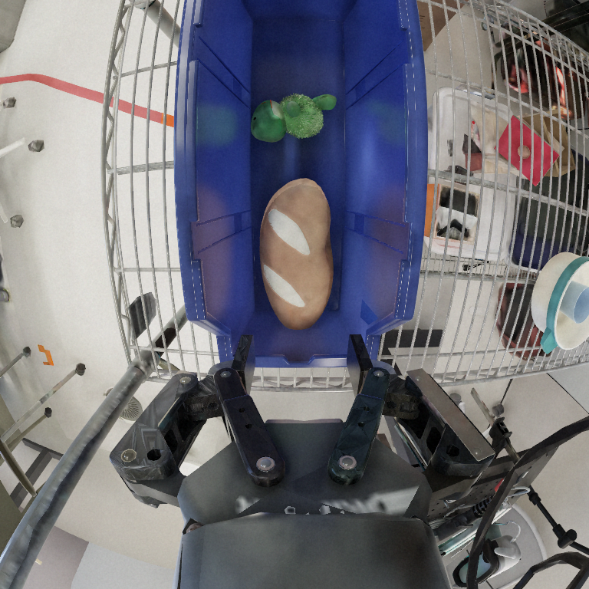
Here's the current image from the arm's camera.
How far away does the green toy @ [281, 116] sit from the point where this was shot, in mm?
214 millimetres
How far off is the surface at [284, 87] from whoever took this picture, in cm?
23.1 centimetres
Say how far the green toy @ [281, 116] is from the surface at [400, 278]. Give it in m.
0.166 metres
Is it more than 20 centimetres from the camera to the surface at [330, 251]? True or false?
true
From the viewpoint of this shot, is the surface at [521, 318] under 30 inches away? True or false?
false
